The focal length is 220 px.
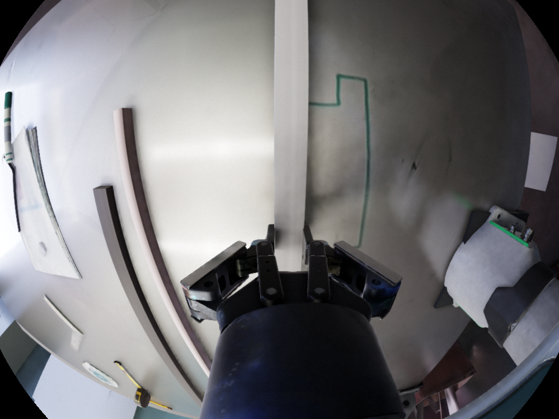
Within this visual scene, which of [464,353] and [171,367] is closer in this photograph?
[171,367]

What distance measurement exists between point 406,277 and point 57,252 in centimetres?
57.2

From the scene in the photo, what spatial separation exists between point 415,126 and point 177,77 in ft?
0.788

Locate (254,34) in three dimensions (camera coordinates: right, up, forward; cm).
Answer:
(-2.3, 15.9, 15.1)

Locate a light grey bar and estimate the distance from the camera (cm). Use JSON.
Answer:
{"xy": [291, 248], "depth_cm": 19.9}

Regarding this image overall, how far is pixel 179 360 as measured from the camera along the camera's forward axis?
1.078ft

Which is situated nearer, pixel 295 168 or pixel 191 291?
pixel 191 291

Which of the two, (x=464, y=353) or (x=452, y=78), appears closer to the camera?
(x=452, y=78)

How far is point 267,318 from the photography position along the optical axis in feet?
0.223

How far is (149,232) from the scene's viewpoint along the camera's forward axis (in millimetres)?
212

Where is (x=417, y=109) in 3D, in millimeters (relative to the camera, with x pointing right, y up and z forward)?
(140, 101, 172)

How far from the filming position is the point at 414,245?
0.227 meters

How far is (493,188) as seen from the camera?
19.8cm

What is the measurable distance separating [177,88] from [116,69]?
93mm

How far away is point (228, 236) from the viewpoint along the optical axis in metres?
0.223

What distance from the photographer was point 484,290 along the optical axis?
0.170 meters

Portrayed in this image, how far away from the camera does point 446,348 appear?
338 mm

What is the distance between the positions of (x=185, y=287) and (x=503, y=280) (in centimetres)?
32.6

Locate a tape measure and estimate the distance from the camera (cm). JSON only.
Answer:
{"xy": [141, 396], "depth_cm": 41.1}
